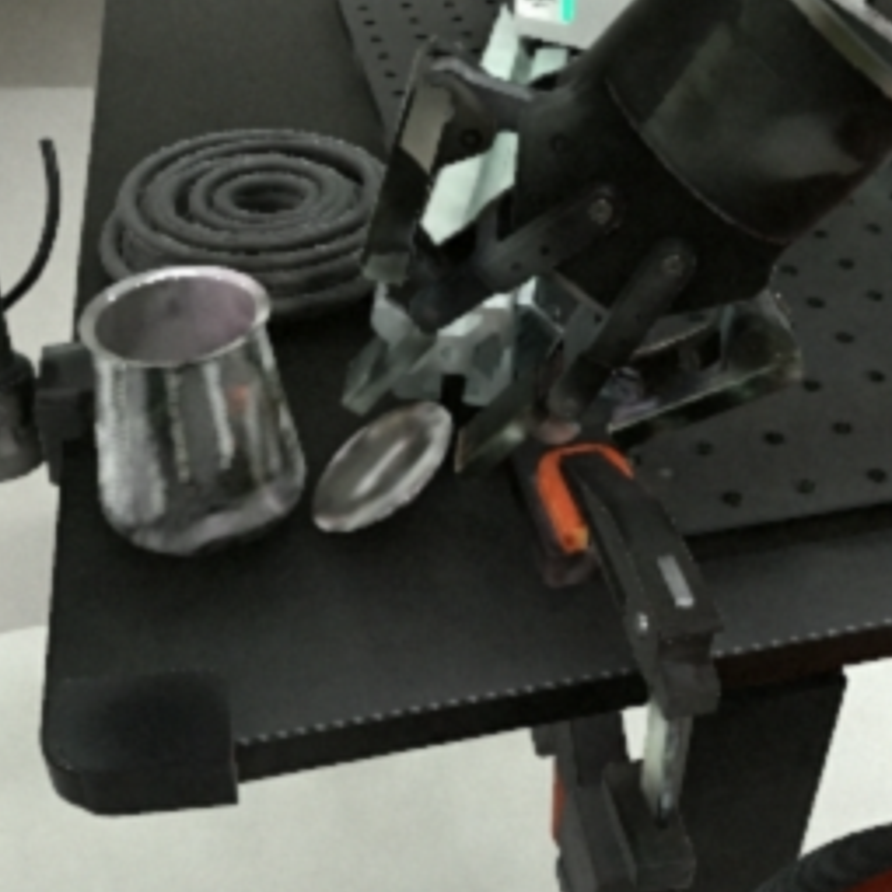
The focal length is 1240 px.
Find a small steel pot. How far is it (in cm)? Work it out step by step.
Location: (180, 355)
Endpoints: (160, 269), (216, 552)
Size in the image = sqrt((216 - 160)^2 + (552 - 269)^2) = 288 px
True size ≈ 8.7 cm
Depth = focal length * true size / size in the image = 1240 * 8.7 / 288 = 37.5 cm
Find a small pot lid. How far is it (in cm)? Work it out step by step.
Location: (390, 463)
Endpoints: (314, 523), (448, 416)
Size in the image = sqrt((448 - 314)^2 + (523 - 416)^2) = 171 px
True size ≈ 5.3 cm
Depth = focal length * true size / size in the image = 1240 * 5.3 / 171 = 38.4 cm
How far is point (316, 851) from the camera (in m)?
1.15
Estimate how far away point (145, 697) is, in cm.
32.9
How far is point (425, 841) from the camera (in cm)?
116.5
